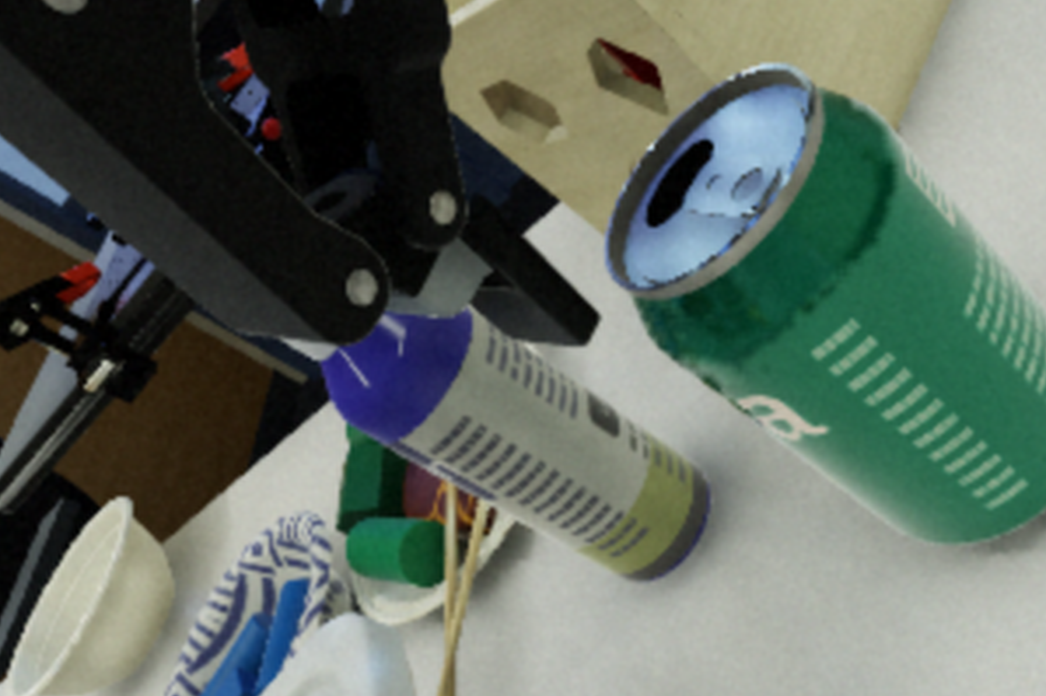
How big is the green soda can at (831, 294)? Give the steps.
Physical span: about 12.5 cm
Edge pixels: (666, 129), (1045, 508)
Span in pixels = sqrt((1045 - 666)^2 + (508 - 129)^2) = 536 px
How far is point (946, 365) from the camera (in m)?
0.202
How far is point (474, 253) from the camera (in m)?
0.155
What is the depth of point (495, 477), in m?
0.292
